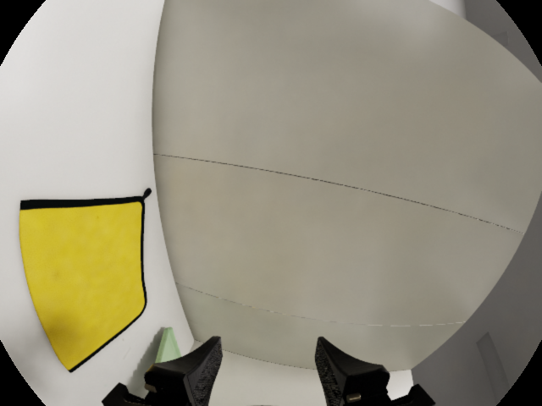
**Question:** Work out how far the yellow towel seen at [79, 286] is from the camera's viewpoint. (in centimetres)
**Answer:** Looks like 22.3 cm.

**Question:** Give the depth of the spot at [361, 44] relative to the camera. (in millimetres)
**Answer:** Approximately 256 mm.

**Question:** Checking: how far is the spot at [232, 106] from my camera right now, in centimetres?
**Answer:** The spot at [232, 106] sits about 34.4 cm away.

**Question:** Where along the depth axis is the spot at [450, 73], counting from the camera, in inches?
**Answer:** Depth: 9.0 in.

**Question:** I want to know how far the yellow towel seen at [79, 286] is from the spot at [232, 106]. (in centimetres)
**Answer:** Around 41.8 cm, point to point.

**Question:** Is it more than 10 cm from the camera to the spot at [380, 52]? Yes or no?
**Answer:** Yes

